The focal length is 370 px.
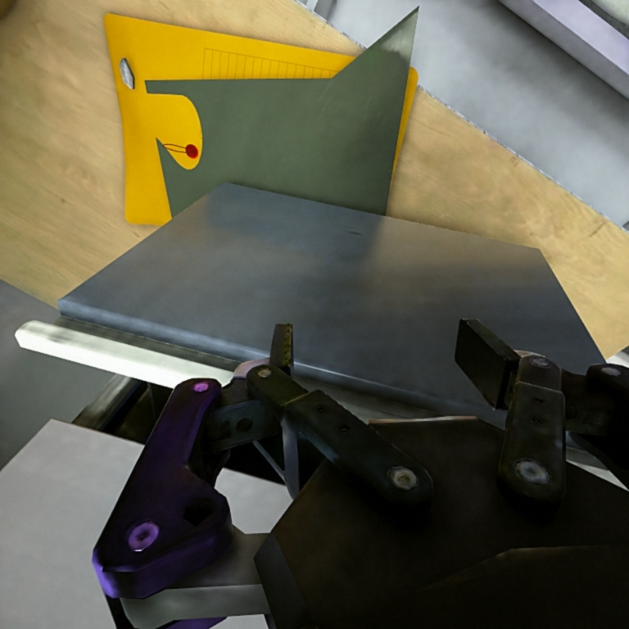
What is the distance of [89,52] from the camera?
446mm

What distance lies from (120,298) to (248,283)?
0.090 m

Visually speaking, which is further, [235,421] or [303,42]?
[303,42]

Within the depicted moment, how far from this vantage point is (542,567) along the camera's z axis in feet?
0.131

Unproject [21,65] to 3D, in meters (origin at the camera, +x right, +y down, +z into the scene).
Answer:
(-0.372, -0.316, 0.473)

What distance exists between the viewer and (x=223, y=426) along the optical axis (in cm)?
11.4

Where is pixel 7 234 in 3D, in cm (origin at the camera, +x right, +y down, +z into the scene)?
(-53.4, -13.9, 64.7)

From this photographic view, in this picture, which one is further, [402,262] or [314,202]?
[314,202]

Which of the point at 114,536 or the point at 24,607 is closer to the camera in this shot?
the point at 114,536

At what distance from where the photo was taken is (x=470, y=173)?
0.431 meters

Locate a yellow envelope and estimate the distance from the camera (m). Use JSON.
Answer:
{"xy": [138, 48], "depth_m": 0.418}

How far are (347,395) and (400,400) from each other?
0.032 m

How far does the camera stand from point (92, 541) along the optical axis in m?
0.210

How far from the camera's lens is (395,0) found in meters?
0.466

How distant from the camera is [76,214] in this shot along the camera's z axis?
590 mm

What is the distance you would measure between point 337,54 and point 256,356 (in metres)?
0.340

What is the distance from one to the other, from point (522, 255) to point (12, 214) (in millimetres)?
763

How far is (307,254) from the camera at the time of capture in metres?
0.340
